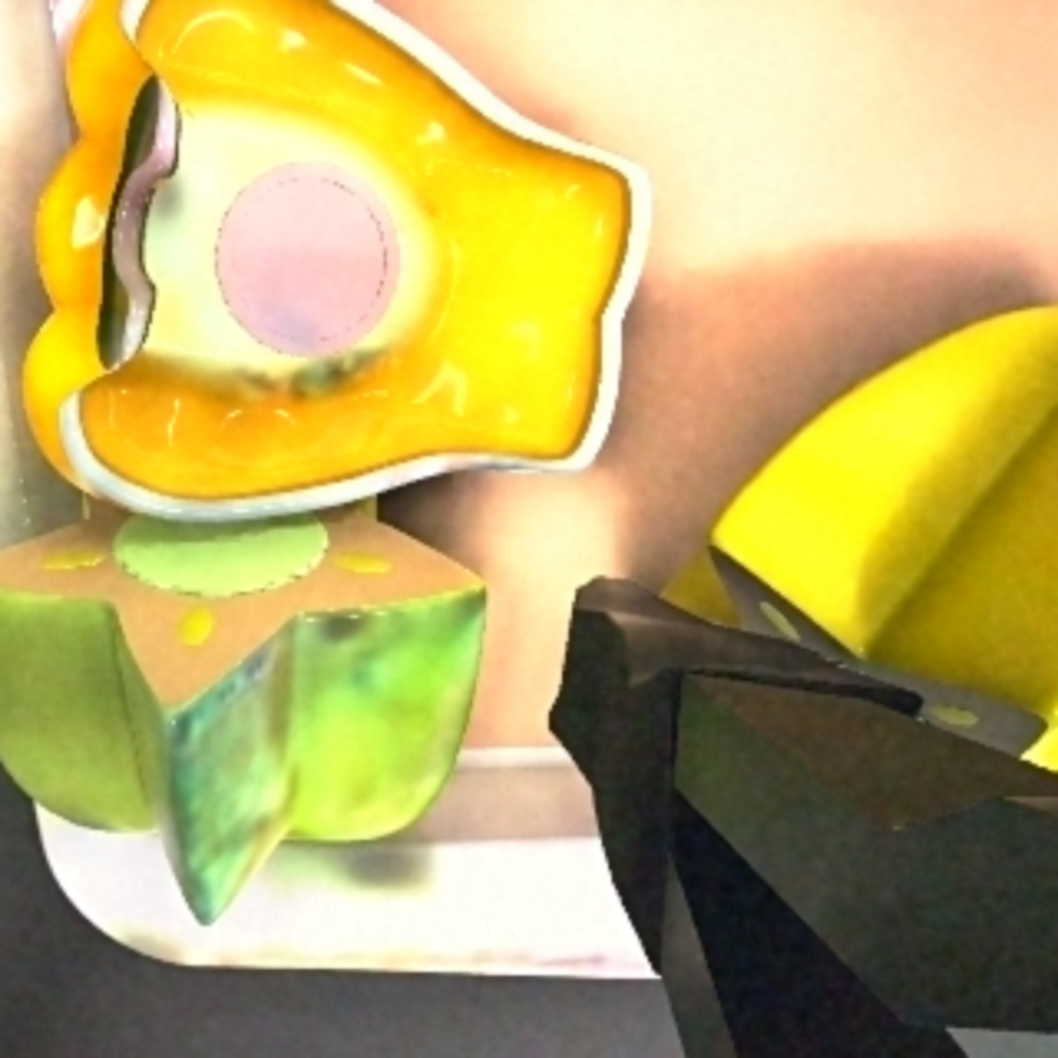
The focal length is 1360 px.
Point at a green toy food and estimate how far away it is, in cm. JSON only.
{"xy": [325, 619], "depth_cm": 11.4}
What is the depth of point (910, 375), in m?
0.123
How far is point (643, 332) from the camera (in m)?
0.145
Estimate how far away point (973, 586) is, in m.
0.113
